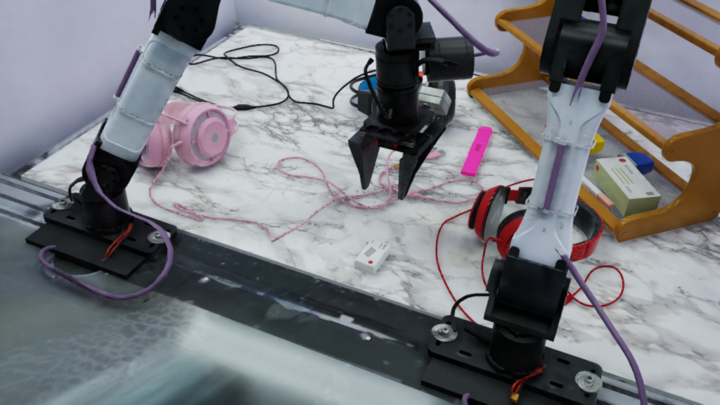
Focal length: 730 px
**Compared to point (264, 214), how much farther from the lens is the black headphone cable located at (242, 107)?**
0.255 metres.

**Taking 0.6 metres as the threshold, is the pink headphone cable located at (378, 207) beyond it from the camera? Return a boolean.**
True

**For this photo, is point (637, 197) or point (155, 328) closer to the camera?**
Point (155, 328).

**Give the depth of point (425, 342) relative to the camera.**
0.922 metres.

